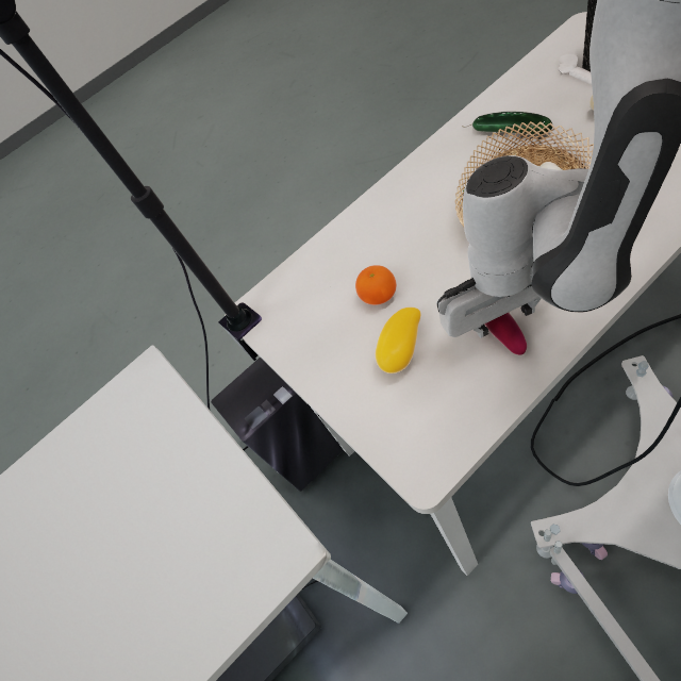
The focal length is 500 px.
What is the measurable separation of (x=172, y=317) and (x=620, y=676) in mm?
1962

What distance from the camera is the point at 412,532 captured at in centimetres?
143.3

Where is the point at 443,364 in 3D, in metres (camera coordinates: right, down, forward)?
(0.172, 0.040, 0.842)

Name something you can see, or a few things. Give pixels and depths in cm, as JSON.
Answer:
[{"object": "tan wicker basket", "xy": [544, 151], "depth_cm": 101.8}, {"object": "yellow mango", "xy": [396, 343], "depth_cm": 82.2}, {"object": "orange fruit", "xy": [375, 280], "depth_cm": 91.1}, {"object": "white long-handled utensil", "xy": [569, 67], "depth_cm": 117.3}]

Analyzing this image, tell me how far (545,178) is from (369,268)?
401 mm

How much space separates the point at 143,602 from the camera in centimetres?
76.8

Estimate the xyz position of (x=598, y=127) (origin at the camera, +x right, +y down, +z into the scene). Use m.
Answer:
(0.231, -0.191, 0.450)

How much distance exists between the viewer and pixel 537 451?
1.453 meters

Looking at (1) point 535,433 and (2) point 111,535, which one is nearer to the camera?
(2) point 111,535

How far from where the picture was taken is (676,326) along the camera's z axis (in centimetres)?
153.7

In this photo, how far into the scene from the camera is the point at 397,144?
8.043 feet

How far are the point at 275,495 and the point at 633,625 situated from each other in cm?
96.5

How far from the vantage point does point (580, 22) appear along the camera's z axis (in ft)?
4.145

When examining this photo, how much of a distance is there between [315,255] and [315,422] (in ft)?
1.787

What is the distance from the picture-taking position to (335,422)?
84.1 cm

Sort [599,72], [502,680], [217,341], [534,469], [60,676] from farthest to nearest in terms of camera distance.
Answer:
[217,341] → [534,469] → [502,680] → [60,676] → [599,72]

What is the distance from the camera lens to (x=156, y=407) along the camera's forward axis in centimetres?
97.7

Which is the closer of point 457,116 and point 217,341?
point 457,116
